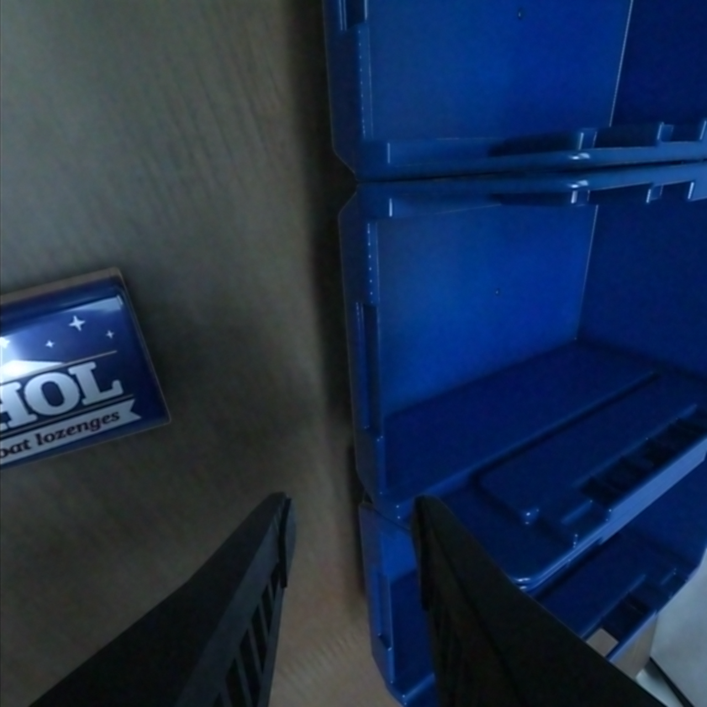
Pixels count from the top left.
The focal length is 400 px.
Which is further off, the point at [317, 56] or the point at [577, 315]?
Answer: The point at [577, 315]
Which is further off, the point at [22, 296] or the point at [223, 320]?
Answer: The point at [223, 320]
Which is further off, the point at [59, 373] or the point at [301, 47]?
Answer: The point at [301, 47]
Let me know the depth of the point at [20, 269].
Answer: 96 mm
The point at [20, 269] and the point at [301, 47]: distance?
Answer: 94 mm
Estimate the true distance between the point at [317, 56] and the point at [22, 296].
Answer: 99 mm
